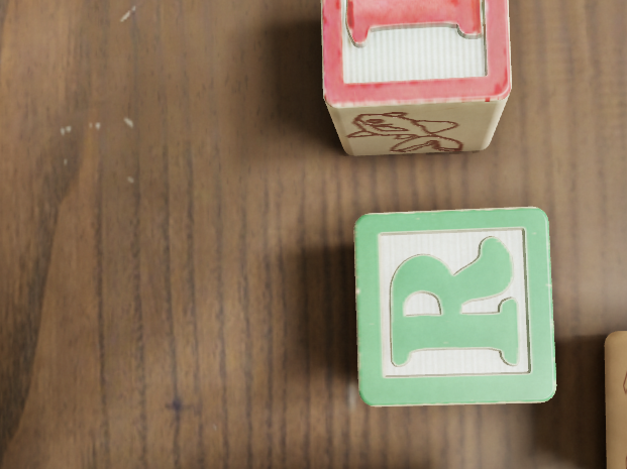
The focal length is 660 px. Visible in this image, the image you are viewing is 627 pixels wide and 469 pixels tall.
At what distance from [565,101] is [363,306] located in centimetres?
6.4

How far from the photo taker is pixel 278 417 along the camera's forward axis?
0.130m

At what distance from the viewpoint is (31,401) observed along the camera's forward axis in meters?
0.139

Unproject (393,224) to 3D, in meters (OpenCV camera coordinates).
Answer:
(0.012, -0.002, 0.102)

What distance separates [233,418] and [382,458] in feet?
0.101

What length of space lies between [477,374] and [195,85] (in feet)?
0.279

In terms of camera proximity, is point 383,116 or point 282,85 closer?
point 383,116

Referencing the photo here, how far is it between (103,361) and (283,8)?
3.22 inches

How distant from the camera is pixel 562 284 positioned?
12.5cm

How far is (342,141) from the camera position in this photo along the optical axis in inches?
4.98

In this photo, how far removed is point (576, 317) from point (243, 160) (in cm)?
7.4

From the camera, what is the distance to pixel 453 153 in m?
0.133

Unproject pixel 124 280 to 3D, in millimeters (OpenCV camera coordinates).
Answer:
(-39, 10, 139)

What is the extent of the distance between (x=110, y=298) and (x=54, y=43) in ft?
0.183

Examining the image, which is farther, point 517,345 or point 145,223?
point 145,223

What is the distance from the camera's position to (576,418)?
121 millimetres

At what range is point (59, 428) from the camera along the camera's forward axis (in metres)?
0.137

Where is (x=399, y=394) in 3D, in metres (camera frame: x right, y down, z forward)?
(0.013, 0.024, 0.098)

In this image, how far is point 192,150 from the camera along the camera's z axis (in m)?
0.141

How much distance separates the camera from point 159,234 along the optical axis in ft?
0.458
